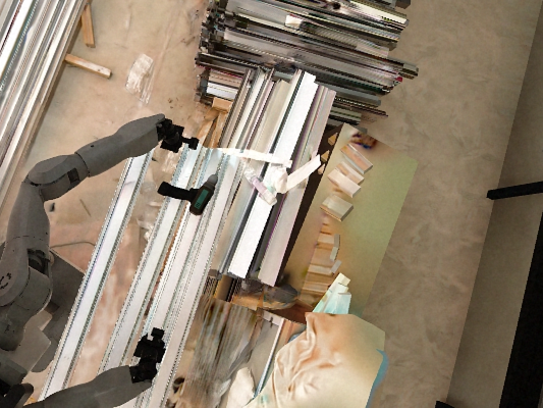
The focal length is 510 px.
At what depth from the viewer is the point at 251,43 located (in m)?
2.613

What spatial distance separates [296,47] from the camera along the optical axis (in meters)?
2.693

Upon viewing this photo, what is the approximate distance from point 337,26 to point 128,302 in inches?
71.46

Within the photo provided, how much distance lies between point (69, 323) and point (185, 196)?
2.062 feet

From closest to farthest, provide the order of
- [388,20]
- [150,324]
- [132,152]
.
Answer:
1. [132,152]
2. [150,324]
3. [388,20]

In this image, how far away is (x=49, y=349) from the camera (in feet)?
7.853

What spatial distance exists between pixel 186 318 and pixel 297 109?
1010 mm

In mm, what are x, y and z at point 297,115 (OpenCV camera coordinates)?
(116, -387, 2242)

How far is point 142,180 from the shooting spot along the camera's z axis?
1954 mm

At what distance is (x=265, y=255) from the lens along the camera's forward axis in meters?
2.220

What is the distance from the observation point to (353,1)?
2.660 m

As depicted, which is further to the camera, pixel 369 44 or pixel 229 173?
pixel 369 44

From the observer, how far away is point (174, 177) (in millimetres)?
1993

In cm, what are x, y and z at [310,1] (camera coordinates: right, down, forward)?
(20.3, -106.5, 269.0)

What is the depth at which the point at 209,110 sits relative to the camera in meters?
2.781

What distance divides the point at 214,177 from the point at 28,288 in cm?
87.8

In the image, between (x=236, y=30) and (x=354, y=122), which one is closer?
(x=236, y=30)
